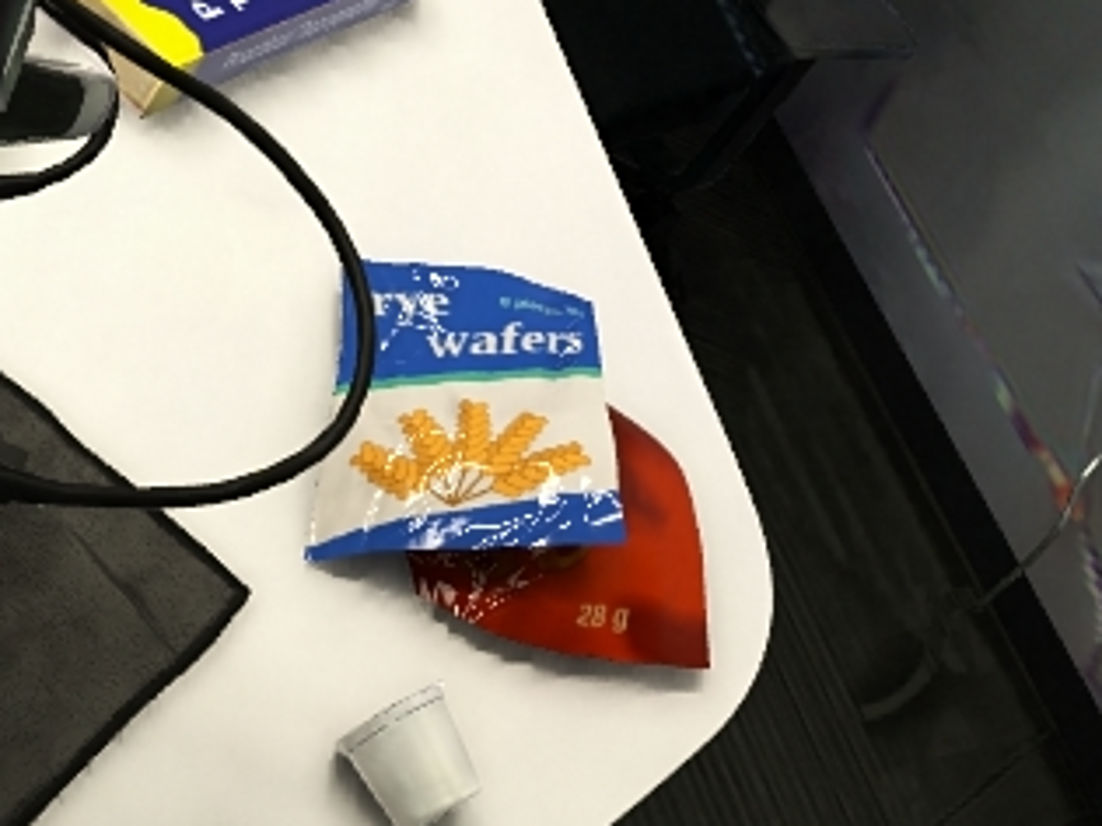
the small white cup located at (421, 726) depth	24 in.
